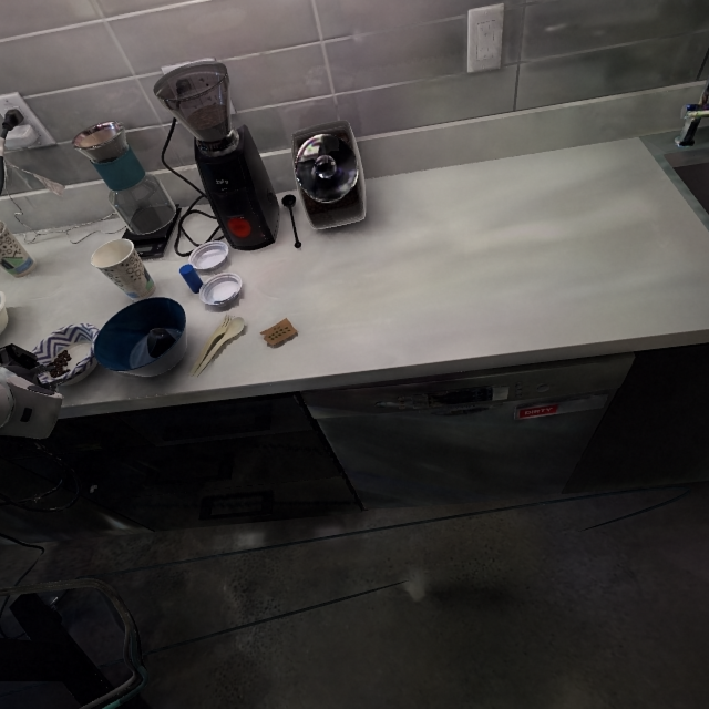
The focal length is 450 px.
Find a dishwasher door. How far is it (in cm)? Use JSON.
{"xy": [503, 420], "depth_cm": 93.9}
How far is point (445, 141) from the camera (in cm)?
107.1
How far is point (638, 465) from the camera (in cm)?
124.3
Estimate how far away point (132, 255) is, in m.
0.920
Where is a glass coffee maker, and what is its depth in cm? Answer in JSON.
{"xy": [140, 192], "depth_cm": 103.1}
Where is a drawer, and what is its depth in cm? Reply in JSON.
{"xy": [290, 464], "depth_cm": 112.4}
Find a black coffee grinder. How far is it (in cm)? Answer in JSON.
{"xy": [224, 157], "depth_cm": 89.1}
